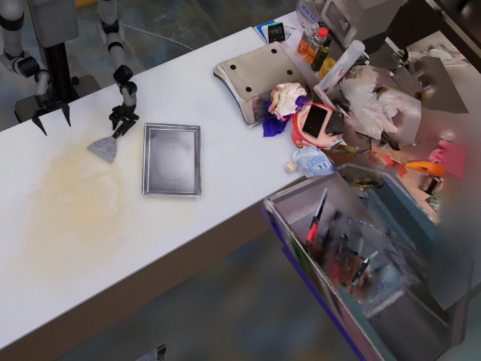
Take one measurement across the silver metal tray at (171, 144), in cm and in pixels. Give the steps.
Real size ≈ 24.2 cm
Opposite edges: (142, 159), (200, 161)
Apparent size = √((200 − 142)² + (161 − 159)²) = 58 px
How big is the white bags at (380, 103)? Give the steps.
Real size ≈ 44.0 cm
Opposite edges: (347, 73), (415, 136)
Apparent size = √((415 − 347)² + (136 − 73)²) = 93 px
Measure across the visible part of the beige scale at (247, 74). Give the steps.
Real size ≈ 33.9 cm
Opposite edges: (233, 96), (297, 68)
Apparent size = √((297 − 233)² + (96 − 68)²) = 70 px
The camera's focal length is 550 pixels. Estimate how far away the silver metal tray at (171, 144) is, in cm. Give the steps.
Distance = focal length × real size / apparent size = 550 × 24.2 / 58 = 229.5 cm
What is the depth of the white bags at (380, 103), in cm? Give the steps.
Distance = focal length × real size / apparent size = 550 × 44.0 / 93 = 260.2 cm
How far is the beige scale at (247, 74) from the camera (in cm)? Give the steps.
Distance = focal length × real size / apparent size = 550 × 33.9 / 70 = 266.4 cm
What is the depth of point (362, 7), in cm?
237.1
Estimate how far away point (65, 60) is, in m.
2.68
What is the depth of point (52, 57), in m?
2.64
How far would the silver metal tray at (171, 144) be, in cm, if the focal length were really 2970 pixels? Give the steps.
Distance = focal length × real size / apparent size = 2970 × 24.2 / 58 = 1239.2 cm
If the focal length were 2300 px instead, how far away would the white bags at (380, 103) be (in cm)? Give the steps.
Distance = focal length × real size / apparent size = 2300 × 44.0 / 93 = 1088.2 cm
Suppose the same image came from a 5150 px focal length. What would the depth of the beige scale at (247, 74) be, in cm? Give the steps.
Distance = focal length × real size / apparent size = 5150 × 33.9 / 70 = 2494.1 cm
